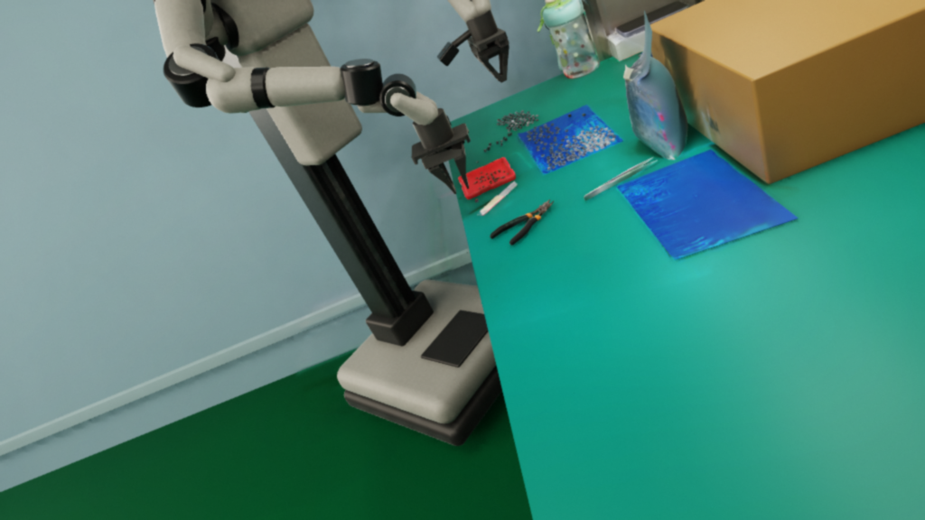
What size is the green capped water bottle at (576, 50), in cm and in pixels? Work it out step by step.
Physical size ~ 12.5 cm
Opposite edges: (568, 22), (584, 75)
Size in pixels = sqrt((584 - 568)**2 + (75 - 22)**2) = 55 px
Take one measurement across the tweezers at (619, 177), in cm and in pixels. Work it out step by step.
Physical size ~ 11.3 cm
Opposite edges: (583, 198), (645, 164)
Size in pixels = sqrt((645 - 583)**2 + (198 - 164)**2) = 71 px
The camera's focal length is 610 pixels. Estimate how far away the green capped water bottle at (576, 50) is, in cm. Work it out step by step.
Distance = focal length * physical size / size in pixels = 610 * 12.5 / 55 = 138.6 cm
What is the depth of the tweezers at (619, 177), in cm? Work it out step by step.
Distance = focal length * physical size / size in pixels = 610 * 11.3 / 71 = 97.1 cm
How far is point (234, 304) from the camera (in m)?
2.121
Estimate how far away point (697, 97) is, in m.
0.933
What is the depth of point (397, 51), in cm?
176.4
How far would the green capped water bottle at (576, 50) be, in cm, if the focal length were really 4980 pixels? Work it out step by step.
Distance = focal length * physical size / size in pixels = 4980 * 12.5 / 55 = 1131.8 cm
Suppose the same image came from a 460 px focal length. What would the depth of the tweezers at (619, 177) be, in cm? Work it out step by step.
Distance = focal length * physical size / size in pixels = 460 * 11.3 / 71 = 73.2 cm
